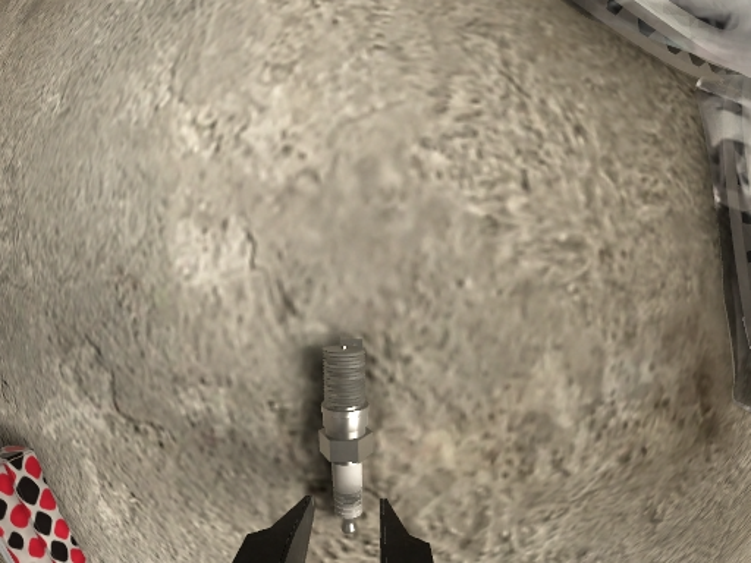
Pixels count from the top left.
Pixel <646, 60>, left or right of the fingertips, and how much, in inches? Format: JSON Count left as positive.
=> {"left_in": -6.0}
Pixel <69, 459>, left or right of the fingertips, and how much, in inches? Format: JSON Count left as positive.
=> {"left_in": 5.9}
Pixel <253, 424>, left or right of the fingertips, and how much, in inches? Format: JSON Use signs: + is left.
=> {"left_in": 1.4}
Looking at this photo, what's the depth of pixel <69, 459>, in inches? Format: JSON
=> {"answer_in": 4.7}
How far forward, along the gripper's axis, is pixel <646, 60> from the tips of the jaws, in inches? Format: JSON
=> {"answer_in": 0.6}
